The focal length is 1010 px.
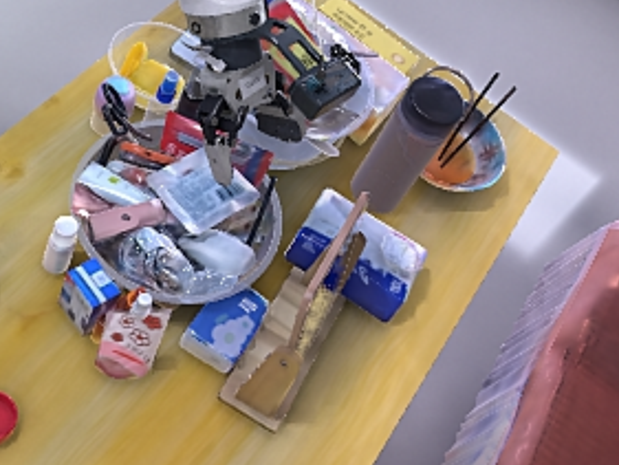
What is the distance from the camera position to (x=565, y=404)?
1.62 metres

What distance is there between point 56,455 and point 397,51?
2.417 ft

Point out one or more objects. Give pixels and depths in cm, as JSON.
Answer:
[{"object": "wooden stand", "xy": [305, 305], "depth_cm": 101.3}, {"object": "pink snap case", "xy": [117, 217], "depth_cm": 114.2}, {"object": "yellow box", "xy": [338, 9], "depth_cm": 147.3}, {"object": "round tub", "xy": [272, 239], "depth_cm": 124.0}]

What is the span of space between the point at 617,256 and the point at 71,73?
3.894 ft

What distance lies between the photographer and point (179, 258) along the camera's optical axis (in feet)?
3.72

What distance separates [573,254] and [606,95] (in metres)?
0.92

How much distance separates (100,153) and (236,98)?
306 mm

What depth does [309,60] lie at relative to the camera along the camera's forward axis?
49.62 inches

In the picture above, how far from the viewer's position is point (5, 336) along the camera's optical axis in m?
1.13

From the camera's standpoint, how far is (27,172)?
1246 millimetres

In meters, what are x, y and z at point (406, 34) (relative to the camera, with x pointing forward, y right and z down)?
(2.608, 0.254, -0.518)

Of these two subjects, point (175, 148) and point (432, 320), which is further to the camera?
point (432, 320)

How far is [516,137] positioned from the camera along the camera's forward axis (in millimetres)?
1574

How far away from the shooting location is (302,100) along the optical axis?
3.017ft

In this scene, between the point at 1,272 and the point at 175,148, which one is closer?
the point at 1,272

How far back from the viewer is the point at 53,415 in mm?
1105

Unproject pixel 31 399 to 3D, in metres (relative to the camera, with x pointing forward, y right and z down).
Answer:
(1.105, -0.292, 0.175)

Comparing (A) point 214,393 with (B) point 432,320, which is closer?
(A) point 214,393
